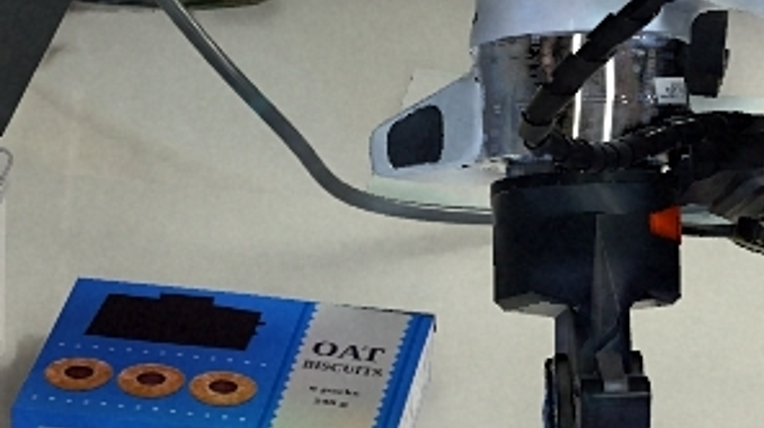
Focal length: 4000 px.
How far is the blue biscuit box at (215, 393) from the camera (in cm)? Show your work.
Physical span: about 20.4 cm
Edge pixels: (28, 374), (417, 415)
Span in pixels = sqrt((417 - 28)^2 + (415 - 374)^2) = 391 px
Depth = focal length * physical span / span in pixels = 4000 * 20.4 / 391 = 208.7 cm
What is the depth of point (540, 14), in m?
1.54
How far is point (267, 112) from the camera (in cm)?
222.7
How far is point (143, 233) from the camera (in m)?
2.32
